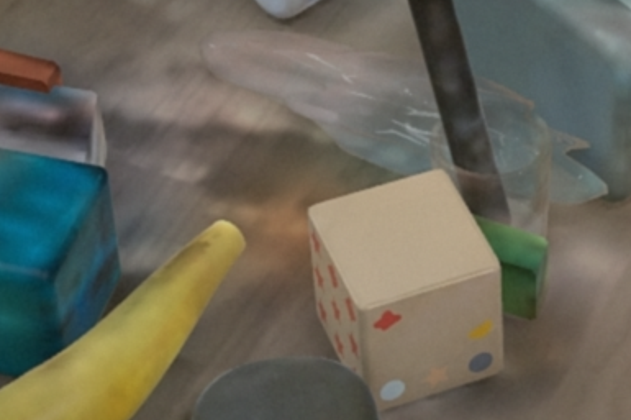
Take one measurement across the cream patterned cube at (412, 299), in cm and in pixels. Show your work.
Real size ~ 7.5 cm
Edges: (377, 185), (440, 391)
Size in pixels = sqrt((440 - 377)**2 + (391 - 185)**2) = 215 px
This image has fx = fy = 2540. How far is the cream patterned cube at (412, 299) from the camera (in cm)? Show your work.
Distance from the camera = focal length * real size / size in pixels = 2540 * 7.5 / 215 = 88.6 cm
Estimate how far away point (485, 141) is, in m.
0.92
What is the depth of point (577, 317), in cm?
91.3
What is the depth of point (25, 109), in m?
0.95
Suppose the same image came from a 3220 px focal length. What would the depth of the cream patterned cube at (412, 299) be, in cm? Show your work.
Distance from the camera = focal length * real size / size in pixels = 3220 * 7.5 / 215 = 112.3 cm
